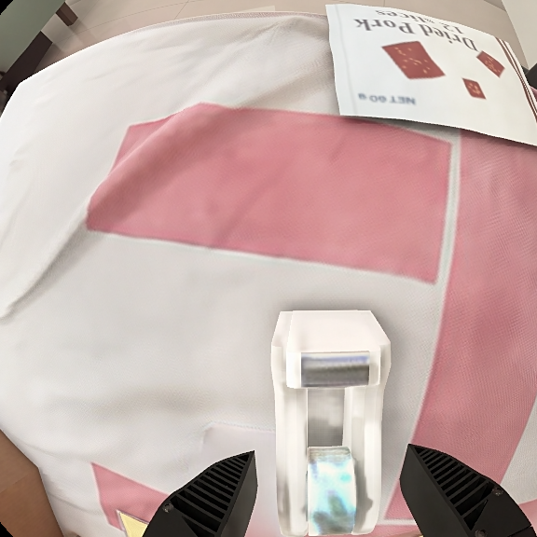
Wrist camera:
Which direction and how far sideways to align the fingertips with the spot at (x=473, y=61)?
=> Right by 10.9 cm
Which way to the spot at (x=403, y=82) from the tool tip, left or right?
=> Right
Teleop check: in the wrist view, should I jog up or down to line up with the spot at (x=473, y=61), and how far?
=> Up by 23.7 cm
If we only count the gripper's forward direction, how far is the white snack packet at (x=479, y=96) from the fingertips?
=> 3.0 cm
Is the separation between the spot at (x=450, y=60) and the tool tip below 10 cm?
=> No
Give the lateral move that would center the gripper on the white snack packet at (x=479, y=96).
=> Right by 10.3 cm
In the hand cam, gripper up or down to aim squarely at the white snack packet at (x=479, y=96)?
=> Up
